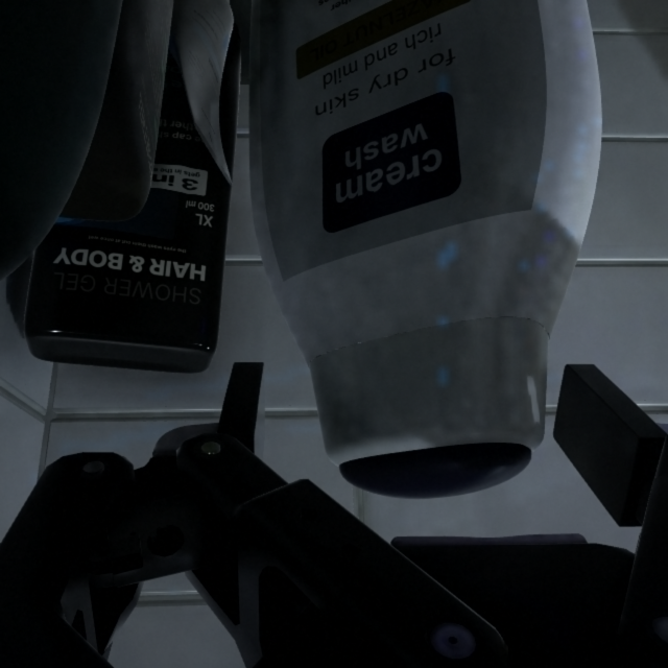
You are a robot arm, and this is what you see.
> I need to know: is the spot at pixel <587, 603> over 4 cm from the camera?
Yes
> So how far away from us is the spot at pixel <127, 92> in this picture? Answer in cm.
Approximately 16 cm
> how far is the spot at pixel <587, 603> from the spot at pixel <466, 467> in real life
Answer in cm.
Approximately 5 cm
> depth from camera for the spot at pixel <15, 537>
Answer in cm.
Approximately 9 cm
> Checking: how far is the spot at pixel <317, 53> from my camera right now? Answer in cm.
Approximately 19 cm
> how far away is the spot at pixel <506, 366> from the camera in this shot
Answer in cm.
Approximately 14 cm
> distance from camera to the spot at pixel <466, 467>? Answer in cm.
Approximately 14 cm
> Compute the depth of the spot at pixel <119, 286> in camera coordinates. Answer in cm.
Approximately 24 cm
